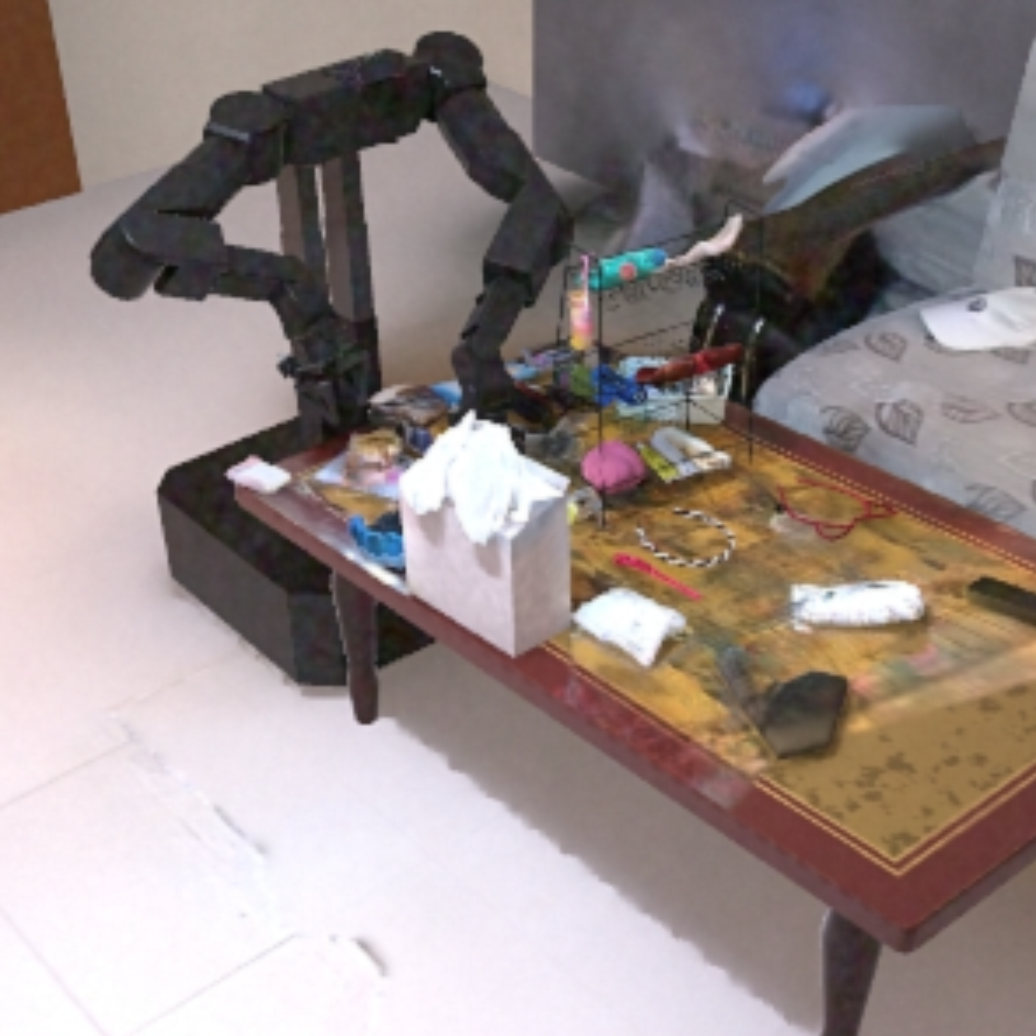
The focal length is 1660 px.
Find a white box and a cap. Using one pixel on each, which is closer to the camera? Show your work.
White box: at (505, 544), depth ~ 226.6 cm
Cap: at (960, 320), depth ~ 325.0 cm
Depths: 226.6 < 325.0
Closer to the camera: white box
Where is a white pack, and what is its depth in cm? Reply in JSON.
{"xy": [624, 617], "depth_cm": 237.2}
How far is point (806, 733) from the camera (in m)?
2.135
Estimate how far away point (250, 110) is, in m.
2.640
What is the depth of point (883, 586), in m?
2.400
